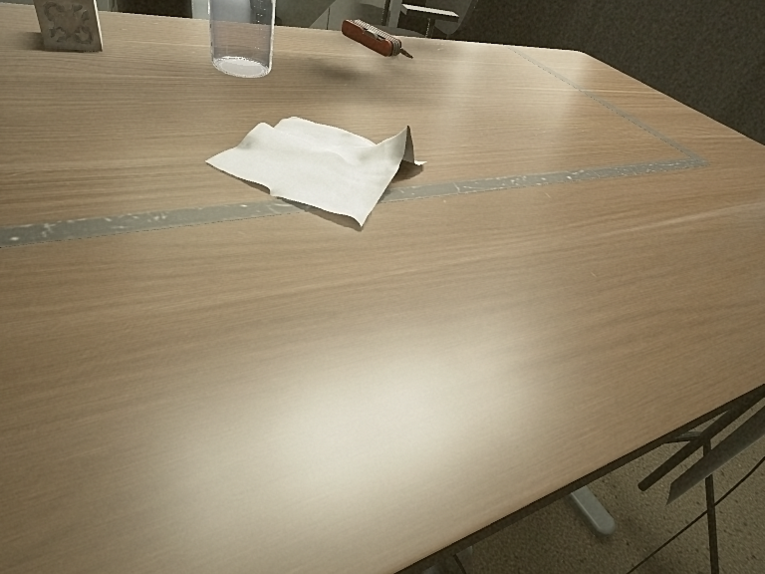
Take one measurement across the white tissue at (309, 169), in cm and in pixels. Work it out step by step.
Actual span ≈ 15.8 cm
Edges: (206, 161), (393, 176)
Span in the image = √((393 - 206)² + (176 - 161)²) = 188 px
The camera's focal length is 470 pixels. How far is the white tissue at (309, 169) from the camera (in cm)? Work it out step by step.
Distance = focal length · actual span / span in the image = 470 · 15.8 / 188 = 39.5 cm
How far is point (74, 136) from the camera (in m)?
0.386
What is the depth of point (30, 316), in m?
0.250
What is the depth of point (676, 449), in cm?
144.9
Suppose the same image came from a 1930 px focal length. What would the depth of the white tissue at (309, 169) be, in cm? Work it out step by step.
Distance = focal length · actual span / span in the image = 1930 · 15.8 / 188 = 162.2 cm
